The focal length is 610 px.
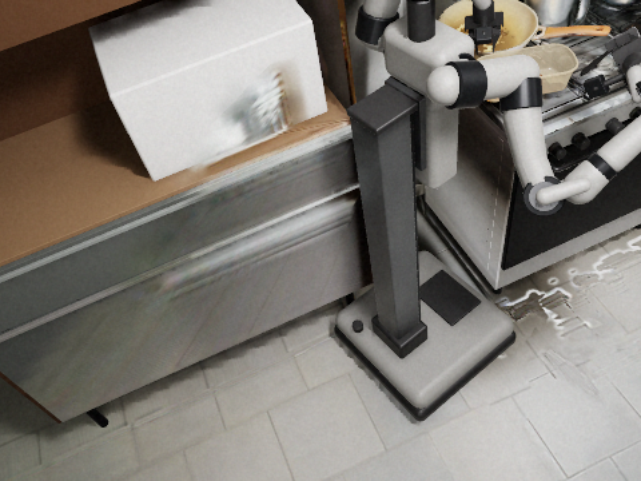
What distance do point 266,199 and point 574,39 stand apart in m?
1.128

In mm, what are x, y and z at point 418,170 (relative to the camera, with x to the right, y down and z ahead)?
(252, -180, 1557)

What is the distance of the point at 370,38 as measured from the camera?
1.396 m

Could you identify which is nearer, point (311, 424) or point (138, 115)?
point (138, 115)

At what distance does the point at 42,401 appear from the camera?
1919mm

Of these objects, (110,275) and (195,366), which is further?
(195,366)

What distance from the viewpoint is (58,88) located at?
1.765 m

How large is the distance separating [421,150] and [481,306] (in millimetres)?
917

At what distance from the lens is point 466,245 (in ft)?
7.864

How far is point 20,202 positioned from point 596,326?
1.999m

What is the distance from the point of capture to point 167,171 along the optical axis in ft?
5.202

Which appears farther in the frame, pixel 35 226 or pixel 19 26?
pixel 35 226

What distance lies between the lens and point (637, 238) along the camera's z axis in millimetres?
2491

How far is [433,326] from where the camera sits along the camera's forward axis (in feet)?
7.088

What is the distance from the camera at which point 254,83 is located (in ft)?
4.932

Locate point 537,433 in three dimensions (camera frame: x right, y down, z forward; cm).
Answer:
(73.8, 65.6, 206.8)

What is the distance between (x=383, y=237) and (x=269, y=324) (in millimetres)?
671
